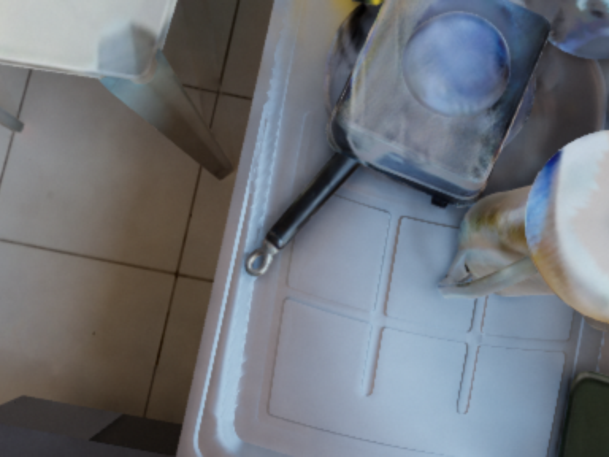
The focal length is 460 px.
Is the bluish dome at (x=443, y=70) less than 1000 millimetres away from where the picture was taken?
yes
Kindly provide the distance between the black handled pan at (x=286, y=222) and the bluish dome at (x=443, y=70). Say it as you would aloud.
two hundred thirty-eight millimetres
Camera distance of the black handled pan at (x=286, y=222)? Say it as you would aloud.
five hundred forty-five millimetres
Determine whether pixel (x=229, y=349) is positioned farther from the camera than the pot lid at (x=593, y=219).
yes
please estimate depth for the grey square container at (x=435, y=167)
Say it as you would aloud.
four hundred eighty-two millimetres
